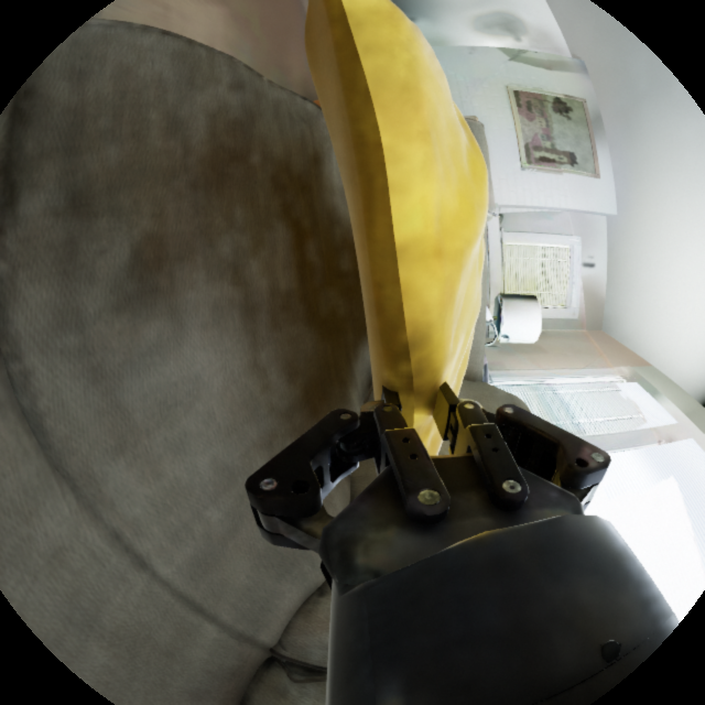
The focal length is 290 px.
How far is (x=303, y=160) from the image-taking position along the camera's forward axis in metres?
0.300

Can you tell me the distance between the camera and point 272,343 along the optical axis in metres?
0.250

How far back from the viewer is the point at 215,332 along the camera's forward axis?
185 mm

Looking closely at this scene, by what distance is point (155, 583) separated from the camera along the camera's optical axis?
0.106m

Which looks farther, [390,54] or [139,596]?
[139,596]

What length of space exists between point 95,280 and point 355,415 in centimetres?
14.7

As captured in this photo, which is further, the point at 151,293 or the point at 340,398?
the point at 340,398

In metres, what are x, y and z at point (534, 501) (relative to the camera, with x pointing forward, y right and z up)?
(0.069, 0.055, -0.045)

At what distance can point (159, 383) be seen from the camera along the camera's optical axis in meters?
0.144

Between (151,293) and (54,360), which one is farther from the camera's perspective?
(151,293)

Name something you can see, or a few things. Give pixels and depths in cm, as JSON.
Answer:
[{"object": "yellow pillow", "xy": [431, 281], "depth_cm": 10.7}]

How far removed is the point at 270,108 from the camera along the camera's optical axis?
226 millimetres

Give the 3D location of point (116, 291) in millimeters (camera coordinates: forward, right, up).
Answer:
(117, -125, 32)

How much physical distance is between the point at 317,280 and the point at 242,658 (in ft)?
1.355

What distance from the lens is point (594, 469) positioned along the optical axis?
72 millimetres

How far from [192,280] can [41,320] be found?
10.0 cm

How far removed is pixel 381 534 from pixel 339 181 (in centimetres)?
47.5

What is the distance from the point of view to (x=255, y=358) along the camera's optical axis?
8.80 inches
